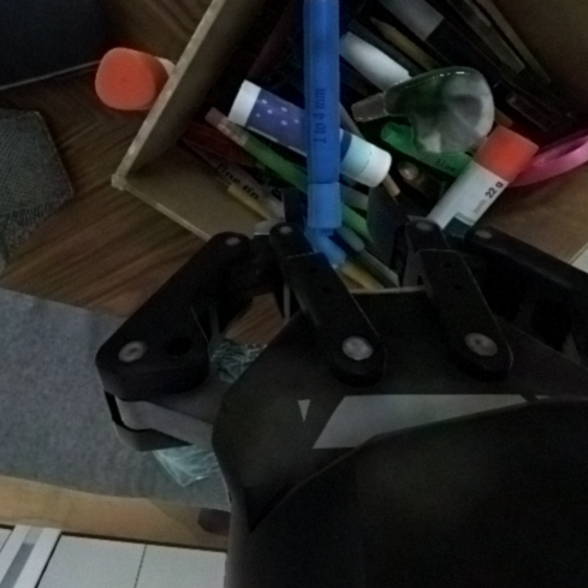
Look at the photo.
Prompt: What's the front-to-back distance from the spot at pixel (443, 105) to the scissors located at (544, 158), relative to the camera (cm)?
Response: ~3.4 cm

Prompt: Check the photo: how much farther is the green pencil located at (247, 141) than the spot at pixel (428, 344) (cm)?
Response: ~9.7 cm

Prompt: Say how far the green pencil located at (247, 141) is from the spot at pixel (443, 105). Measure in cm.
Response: ~11.1 cm

